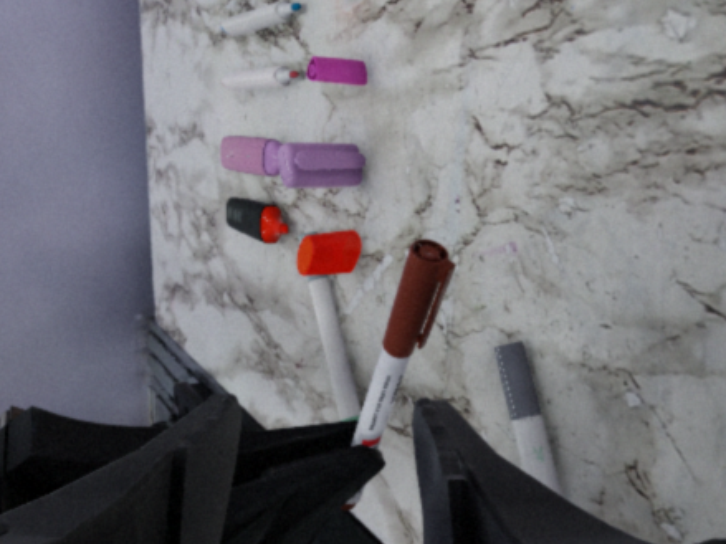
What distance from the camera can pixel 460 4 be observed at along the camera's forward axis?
0.895ft

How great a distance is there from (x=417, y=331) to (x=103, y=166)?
645mm

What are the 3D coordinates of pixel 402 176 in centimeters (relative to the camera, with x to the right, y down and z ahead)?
(2.0, -4.9, 31.8)

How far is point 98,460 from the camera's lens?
8.03 inches

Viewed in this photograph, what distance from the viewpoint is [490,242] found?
271 mm

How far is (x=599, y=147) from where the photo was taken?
22.1cm

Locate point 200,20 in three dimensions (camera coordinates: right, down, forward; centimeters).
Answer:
(-13.5, -20.9, 53.0)

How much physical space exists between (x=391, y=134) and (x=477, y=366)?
12.6 cm

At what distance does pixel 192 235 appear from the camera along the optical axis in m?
0.604

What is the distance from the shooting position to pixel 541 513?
81mm

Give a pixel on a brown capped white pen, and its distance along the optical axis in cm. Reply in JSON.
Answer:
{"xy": [424, 270], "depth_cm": 17.7}

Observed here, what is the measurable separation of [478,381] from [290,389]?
204mm

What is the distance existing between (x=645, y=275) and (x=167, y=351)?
62.0 cm

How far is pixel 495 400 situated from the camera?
0.277m

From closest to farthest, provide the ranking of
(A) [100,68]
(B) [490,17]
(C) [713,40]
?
(C) [713,40], (B) [490,17], (A) [100,68]

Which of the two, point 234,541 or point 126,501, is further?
point 234,541

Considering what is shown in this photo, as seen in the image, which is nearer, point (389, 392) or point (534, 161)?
point (389, 392)

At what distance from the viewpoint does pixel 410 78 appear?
0.306m
